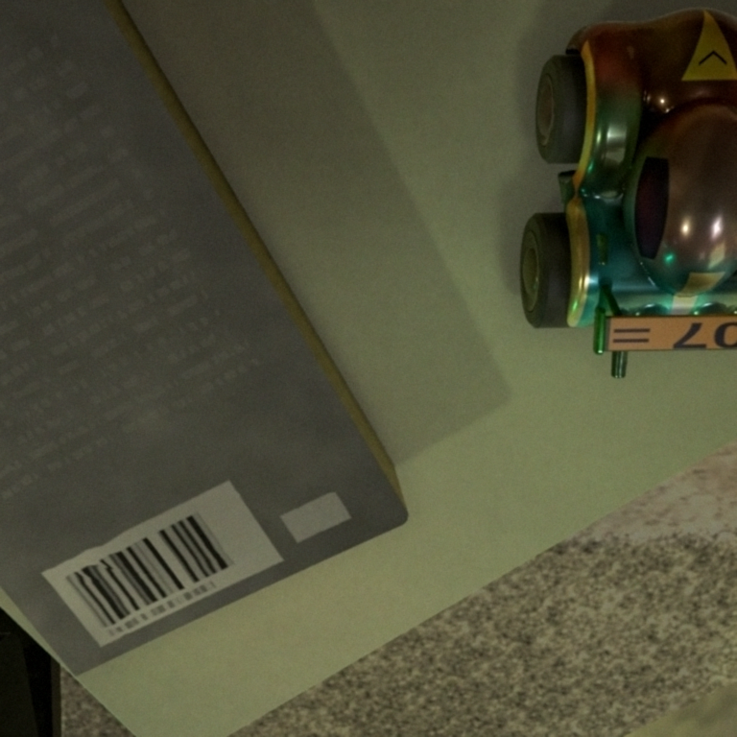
The camera's distance to the spot at column 299, row 80 comes out to 7.7 inches.
The camera's distance to the spot at column 273, row 506 comes out to 7.9 inches.
The camera's distance to the spot at column 382, row 613 comes out to 9.9 inches.
